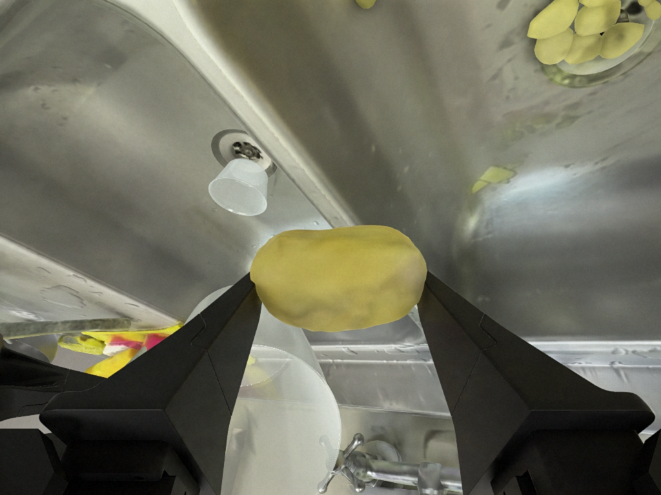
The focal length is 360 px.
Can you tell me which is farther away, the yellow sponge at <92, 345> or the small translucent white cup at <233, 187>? The yellow sponge
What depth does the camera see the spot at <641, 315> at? 324 mm
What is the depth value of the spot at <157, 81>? 349 mm
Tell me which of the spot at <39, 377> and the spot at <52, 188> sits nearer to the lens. The spot at <39, 377>
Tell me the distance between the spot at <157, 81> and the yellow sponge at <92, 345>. 486 mm
